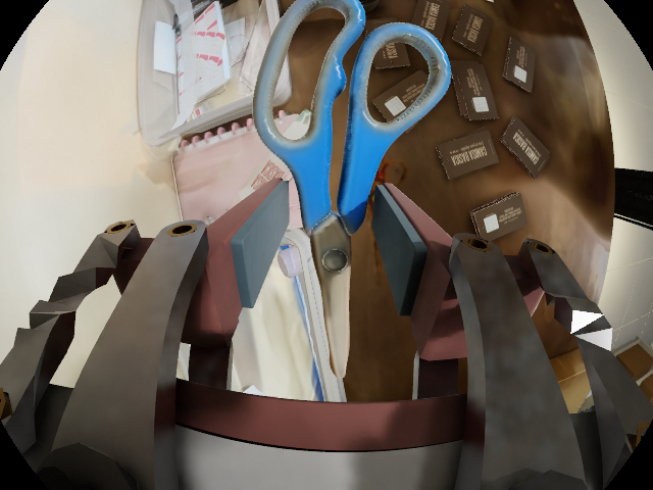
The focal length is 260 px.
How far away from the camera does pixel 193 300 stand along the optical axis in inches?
1.72

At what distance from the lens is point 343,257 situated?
0.364 feet

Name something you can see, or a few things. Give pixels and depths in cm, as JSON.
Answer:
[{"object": "dark brown tag", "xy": [475, 34], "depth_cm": 24.5}, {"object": "clear plastic bin", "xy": [155, 36], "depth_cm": 24.6}, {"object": "blue scissors", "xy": [360, 170], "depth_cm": 9.3}]

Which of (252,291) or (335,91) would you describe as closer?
(252,291)

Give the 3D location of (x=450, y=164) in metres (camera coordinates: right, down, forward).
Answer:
(0.173, -0.112, 0.315)

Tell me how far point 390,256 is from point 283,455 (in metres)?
0.064

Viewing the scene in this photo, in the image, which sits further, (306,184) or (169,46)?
(169,46)

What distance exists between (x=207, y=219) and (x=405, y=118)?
36.1 cm

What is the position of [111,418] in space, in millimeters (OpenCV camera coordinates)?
(-16, 13, 11)

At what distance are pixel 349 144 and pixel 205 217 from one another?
0.353 meters

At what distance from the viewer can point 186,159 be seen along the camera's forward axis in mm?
357

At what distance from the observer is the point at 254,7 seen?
0.247 metres

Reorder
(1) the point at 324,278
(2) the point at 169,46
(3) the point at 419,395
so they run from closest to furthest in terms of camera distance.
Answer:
(3) the point at 419,395 → (1) the point at 324,278 → (2) the point at 169,46

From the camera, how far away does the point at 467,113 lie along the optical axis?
11.45 inches

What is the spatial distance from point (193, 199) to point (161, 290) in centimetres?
40.7

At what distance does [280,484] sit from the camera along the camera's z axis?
0.043ft

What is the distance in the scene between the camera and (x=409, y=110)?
0.275 ft

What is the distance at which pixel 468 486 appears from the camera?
0.033 feet
